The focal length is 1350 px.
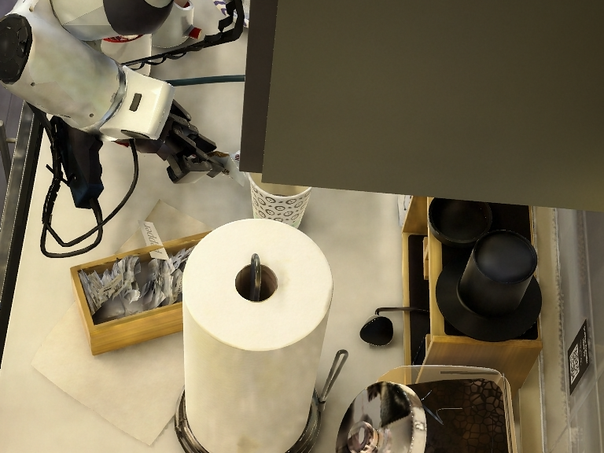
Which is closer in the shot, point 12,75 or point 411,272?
point 12,75

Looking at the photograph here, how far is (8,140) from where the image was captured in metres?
1.89

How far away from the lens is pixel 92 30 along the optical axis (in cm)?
145.0

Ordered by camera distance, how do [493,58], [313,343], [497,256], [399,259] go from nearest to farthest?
[493,58]
[313,343]
[497,256]
[399,259]

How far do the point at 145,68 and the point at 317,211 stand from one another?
299 millimetres

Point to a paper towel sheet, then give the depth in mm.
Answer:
(154, 390), 1566 mm

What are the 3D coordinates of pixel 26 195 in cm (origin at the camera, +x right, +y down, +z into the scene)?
(-35.8, -4.0, 175.2)

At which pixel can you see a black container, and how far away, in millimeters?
(505,293), 1373 millimeters

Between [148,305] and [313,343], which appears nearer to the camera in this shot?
[313,343]

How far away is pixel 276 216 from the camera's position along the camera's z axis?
1636mm

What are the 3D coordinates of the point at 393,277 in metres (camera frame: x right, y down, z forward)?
(0.113, 0.063, 1.673)

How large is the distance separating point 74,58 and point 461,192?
1.886 ft

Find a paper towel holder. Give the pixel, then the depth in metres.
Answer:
(317, 402), 1.542 metres

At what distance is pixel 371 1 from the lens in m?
0.83

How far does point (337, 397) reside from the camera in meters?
1.58

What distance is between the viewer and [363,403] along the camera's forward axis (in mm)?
1431

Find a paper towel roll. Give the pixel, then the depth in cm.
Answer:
(259, 390), 132.3 cm

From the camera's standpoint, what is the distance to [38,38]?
4.586 feet

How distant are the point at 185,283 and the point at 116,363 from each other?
33.7 centimetres

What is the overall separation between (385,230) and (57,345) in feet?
1.42

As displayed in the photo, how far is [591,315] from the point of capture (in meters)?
1.32
